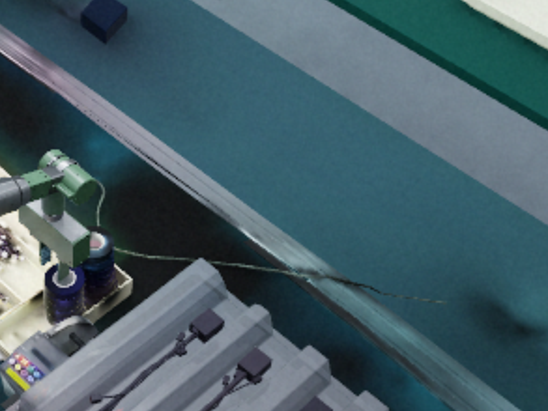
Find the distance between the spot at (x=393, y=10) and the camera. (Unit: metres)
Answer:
approximately 2.99 m
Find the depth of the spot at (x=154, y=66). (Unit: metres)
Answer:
approximately 2.97 m
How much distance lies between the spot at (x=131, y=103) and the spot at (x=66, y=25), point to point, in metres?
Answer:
approximately 0.36 m
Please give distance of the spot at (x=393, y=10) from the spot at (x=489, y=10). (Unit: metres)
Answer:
approximately 0.25 m
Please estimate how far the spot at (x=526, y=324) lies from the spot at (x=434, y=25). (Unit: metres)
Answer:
approximately 0.86 m
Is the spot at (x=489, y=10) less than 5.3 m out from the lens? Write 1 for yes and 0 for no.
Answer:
1
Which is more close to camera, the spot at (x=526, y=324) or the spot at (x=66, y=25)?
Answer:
the spot at (x=526, y=324)
